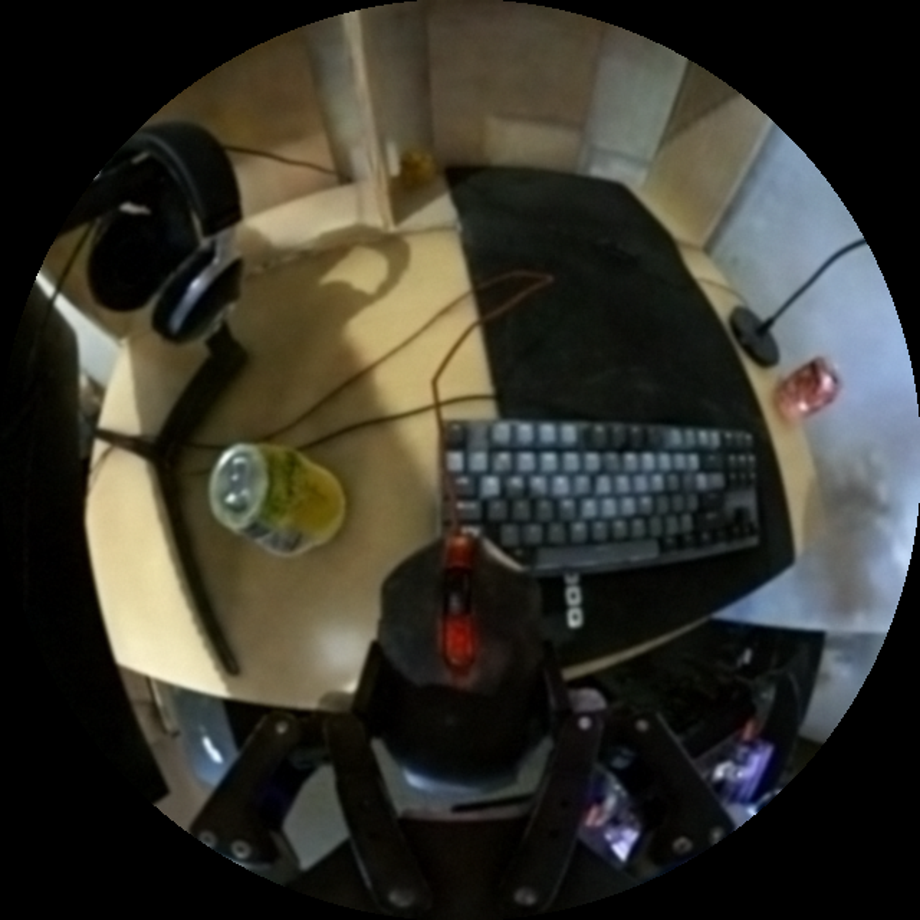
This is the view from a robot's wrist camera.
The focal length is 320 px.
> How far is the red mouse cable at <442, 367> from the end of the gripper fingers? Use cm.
My estimate: 14.7 centimetres.
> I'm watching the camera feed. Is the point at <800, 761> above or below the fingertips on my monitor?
The point at <800, 761> appears below the fingertips in the image.
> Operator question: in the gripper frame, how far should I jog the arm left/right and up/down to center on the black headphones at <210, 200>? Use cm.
Move 16.4 centimetres left and 24.5 centimetres up.
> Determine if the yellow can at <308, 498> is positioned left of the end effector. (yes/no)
yes
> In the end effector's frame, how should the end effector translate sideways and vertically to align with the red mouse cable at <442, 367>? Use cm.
Shift 1.1 centimetres left and 11.6 centimetres up.
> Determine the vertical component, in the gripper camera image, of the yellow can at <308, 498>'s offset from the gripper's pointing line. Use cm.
Move 3.1 centimetres up.
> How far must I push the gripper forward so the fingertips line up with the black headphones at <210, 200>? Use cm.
The black headphones at <210, 200>: 5.3 centimetres.
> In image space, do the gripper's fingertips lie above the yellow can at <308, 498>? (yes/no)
No.
